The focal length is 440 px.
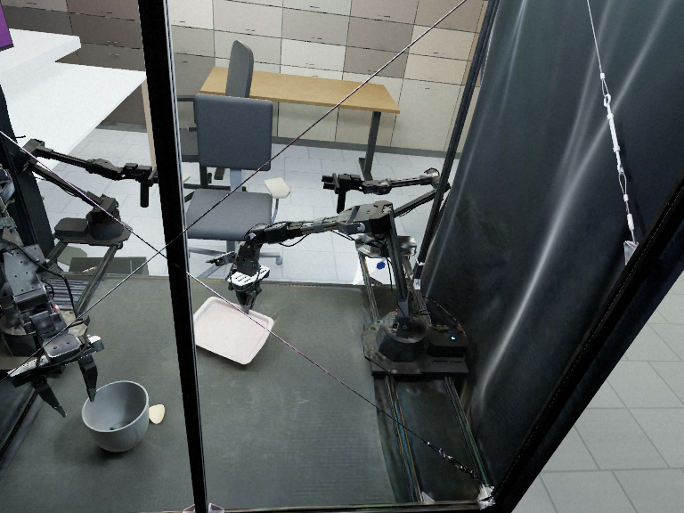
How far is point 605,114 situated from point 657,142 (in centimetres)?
17.3

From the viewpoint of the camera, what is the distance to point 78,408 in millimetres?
1017

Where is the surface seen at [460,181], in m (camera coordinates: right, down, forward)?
(0.353, -0.225, 1.323)

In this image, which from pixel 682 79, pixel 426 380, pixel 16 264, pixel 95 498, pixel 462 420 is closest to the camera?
pixel 682 79

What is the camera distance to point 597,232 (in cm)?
70.0

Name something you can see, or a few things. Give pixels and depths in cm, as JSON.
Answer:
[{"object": "grey pot", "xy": [124, 401], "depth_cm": 98.8}]

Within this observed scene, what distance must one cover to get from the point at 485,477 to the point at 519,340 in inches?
13.15

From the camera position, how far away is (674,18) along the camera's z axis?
0.592 m

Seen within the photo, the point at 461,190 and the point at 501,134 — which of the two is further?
the point at 461,190

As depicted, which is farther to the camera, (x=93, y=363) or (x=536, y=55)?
(x=536, y=55)

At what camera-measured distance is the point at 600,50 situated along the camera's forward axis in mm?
779

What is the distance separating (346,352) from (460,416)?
0.348 metres

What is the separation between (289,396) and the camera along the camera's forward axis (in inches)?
43.89

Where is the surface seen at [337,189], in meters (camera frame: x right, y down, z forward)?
(-0.016, -0.224, 1.471)

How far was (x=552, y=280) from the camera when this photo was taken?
804mm

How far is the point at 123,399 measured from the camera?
3.231 ft

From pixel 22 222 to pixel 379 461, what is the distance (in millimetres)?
1170

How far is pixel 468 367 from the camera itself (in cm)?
132.9
